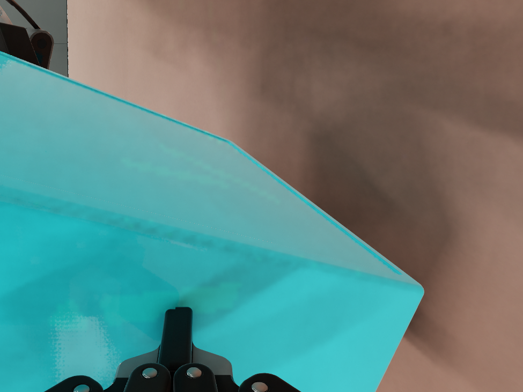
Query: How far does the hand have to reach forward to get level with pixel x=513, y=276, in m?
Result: 0.089 meters
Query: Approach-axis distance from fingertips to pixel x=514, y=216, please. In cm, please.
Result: 9.2 centimeters
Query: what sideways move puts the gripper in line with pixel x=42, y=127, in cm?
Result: 6.4 centimeters left
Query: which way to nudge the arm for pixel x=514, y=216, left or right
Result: right
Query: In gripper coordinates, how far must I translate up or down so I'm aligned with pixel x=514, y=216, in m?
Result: 0.014 meters up
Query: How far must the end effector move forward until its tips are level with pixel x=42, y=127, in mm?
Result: 48 millimeters
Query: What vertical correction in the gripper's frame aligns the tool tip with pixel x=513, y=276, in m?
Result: 0.021 meters down
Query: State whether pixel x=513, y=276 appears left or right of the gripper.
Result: right
